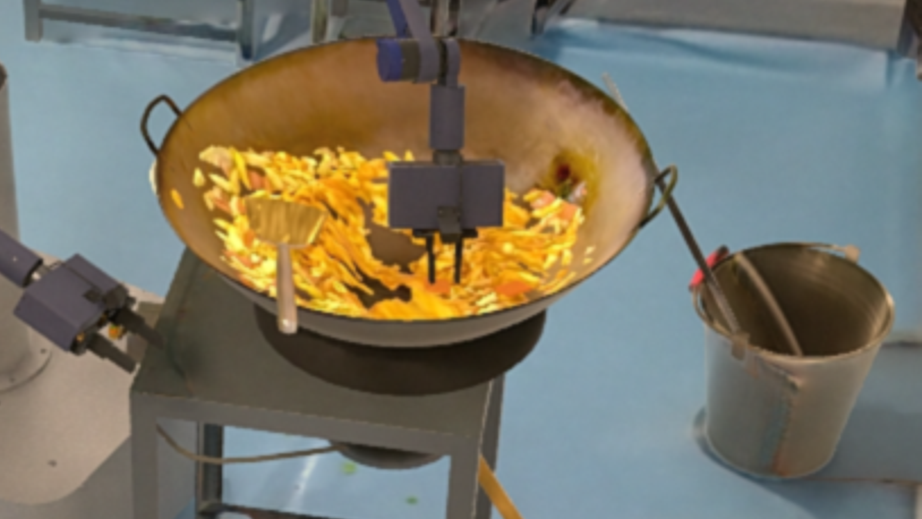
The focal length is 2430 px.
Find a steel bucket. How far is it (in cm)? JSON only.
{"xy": [800, 332], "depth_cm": 417.8}
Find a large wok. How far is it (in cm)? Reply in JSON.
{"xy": [585, 146], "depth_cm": 328.7}
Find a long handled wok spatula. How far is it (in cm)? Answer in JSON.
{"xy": [300, 220], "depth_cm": 326.1}
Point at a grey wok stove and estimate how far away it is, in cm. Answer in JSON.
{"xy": [461, 381], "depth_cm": 316.7}
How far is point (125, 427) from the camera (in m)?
3.706
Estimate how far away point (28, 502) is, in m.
3.576
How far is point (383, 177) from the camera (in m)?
3.402
